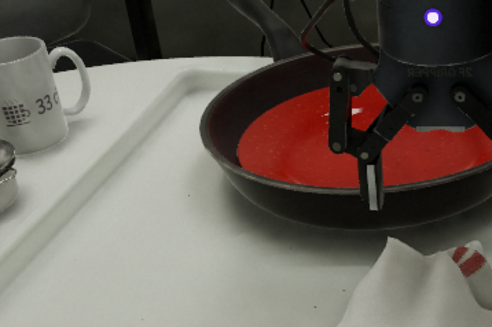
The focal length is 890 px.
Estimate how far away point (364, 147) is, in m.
0.57
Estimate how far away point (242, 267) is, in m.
0.70
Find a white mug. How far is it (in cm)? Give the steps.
Position in the image: (26, 103)
Opposite edges: (14, 37), (50, 146)
Apparent span = √((50 − 14)² + (146 − 37)²) = 115 px
Real span ≈ 12.1 cm
Distance from the camera = focal length × real span ÷ apparent span = 890 × 12.1 ÷ 115 = 93.6 cm
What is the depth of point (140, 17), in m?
1.64
